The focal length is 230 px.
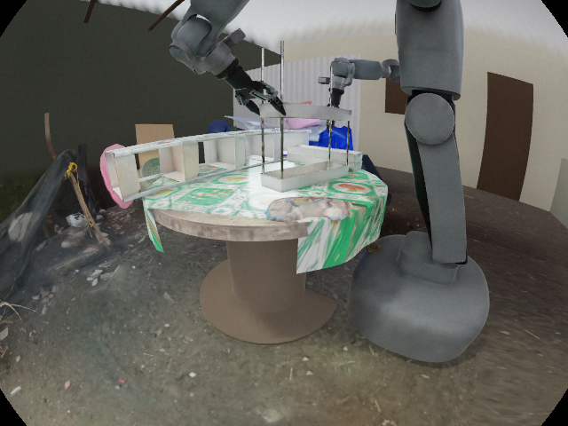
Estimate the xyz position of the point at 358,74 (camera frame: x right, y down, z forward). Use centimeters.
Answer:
(33.1, -60.9, 85.3)

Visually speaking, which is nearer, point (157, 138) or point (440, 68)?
point (440, 68)

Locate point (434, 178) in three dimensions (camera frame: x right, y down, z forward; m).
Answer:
(0.429, -0.098, 0.555)

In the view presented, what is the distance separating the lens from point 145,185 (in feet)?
5.892

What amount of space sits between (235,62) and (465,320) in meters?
0.913

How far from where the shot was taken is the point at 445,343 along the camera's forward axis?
486 mm

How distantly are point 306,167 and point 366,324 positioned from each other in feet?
1.894

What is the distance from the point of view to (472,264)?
70.1 cm

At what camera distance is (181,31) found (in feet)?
1.069

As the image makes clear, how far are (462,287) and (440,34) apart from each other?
785mm

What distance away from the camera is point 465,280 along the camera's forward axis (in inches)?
24.26

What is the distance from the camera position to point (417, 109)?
1.634 ft

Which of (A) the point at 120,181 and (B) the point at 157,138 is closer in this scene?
(A) the point at 120,181

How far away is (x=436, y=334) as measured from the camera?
19.56 inches

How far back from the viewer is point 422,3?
0.319m

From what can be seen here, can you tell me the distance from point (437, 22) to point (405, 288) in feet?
2.614

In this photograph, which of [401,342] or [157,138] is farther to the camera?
[157,138]
